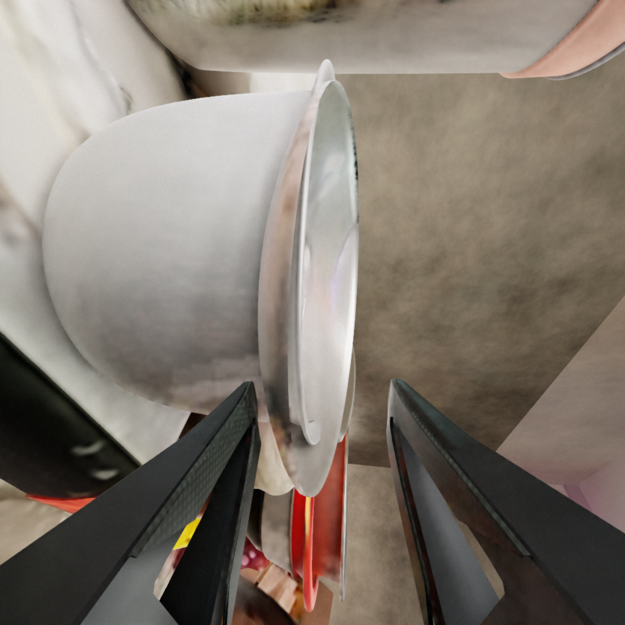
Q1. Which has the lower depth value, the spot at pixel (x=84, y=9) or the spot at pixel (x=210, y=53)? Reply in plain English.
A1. The spot at pixel (x=84, y=9) sits closer.

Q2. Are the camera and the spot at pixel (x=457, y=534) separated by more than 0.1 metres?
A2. no

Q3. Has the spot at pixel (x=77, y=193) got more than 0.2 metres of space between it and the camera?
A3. no

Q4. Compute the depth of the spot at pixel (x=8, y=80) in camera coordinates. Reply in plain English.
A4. Approximately 0.127 metres.

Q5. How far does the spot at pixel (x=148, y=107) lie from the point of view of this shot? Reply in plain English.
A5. It's 0.211 metres away.

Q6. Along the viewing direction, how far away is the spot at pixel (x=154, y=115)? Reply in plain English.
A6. Maybe 0.134 metres.

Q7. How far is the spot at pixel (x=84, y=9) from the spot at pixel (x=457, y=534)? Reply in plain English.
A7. About 0.302 metres, straight-line.

